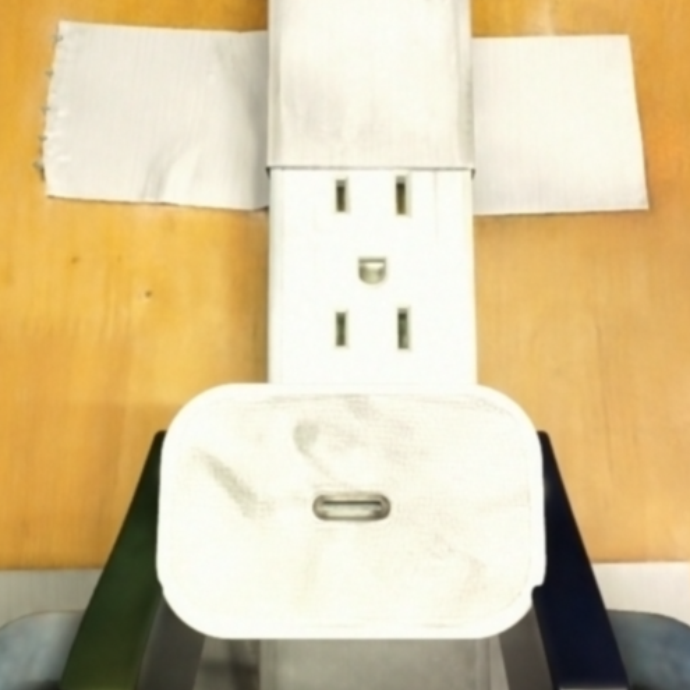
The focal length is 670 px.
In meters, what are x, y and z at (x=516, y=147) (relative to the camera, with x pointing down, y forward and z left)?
(-0.050, 0.168, -0.043)

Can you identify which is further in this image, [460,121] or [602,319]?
[602,319]

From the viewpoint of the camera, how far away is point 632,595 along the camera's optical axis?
0.492ft

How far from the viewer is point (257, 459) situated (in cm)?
7.3

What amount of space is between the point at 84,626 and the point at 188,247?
115 millimetres

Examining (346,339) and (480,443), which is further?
(346,339)

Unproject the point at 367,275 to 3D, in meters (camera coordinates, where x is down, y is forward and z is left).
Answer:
(-0.015, 0.141, -0.005)

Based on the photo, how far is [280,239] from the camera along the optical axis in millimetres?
139

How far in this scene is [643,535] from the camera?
15.3 cm

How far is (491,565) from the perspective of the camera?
0.07 metres

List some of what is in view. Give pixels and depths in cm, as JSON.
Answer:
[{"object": "duct tape", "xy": [529, 116], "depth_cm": 16.9}, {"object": "white charging block", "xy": [308, 474], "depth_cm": 7.3}]

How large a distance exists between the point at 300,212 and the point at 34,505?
0.307 ft

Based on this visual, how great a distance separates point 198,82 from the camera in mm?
174

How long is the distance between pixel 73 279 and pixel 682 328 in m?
0.15

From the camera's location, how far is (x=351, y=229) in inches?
5.47

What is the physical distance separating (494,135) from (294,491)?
0.13 meters

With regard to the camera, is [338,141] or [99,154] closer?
[338,141]

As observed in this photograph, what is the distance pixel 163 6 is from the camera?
180mm
